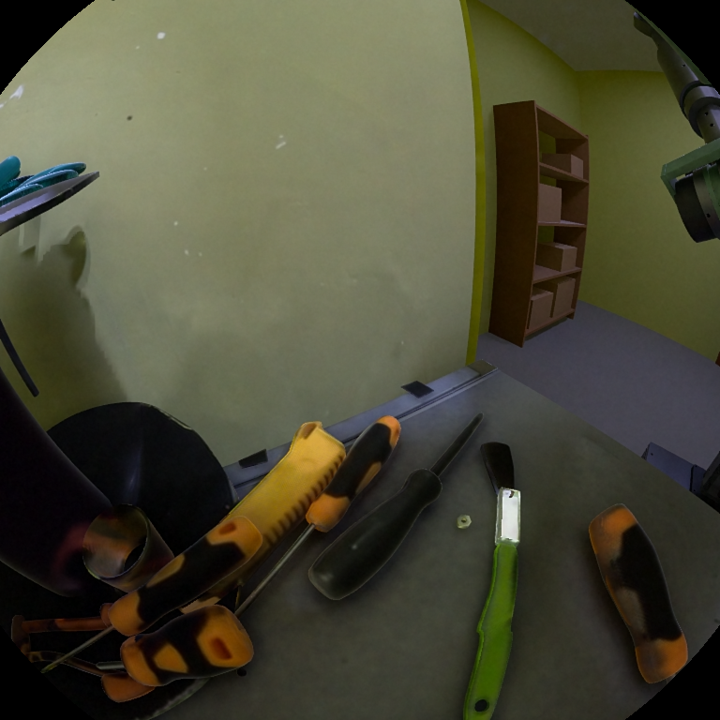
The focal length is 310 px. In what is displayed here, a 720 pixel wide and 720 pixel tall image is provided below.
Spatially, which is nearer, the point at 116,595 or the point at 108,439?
the point at 116,595

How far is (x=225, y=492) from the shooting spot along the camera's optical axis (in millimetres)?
165

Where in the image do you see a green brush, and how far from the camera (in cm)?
(491, 451), 18.8 cm

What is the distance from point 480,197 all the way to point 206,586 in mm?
427

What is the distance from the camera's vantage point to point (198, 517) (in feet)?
0.489

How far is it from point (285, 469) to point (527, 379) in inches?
69.78

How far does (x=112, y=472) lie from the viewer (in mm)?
158

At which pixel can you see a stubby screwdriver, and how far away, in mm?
(212, 645), 71 mm

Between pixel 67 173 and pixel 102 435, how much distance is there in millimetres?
191

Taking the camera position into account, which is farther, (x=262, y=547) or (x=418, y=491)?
(x=418, y=491)

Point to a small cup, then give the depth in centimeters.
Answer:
(109, 527), 11.1 centimeters

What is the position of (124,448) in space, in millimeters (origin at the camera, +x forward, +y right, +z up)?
(174, -173, -65)

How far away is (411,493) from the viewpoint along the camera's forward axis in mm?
153

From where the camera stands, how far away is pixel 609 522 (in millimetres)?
104

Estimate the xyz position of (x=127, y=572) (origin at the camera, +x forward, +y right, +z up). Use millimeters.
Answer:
(85, -102, -93)

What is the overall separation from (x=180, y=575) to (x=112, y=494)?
0.338 feet

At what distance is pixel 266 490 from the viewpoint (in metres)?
0.162

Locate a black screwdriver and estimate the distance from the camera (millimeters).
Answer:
(390, 523), 134 millimeters

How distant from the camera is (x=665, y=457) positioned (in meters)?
0.566

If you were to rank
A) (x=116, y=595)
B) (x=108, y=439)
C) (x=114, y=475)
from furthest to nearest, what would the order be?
(x=108, y=439) > (x=114, y=475) > (x=116, y=595)

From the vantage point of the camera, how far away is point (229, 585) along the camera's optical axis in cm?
11.2
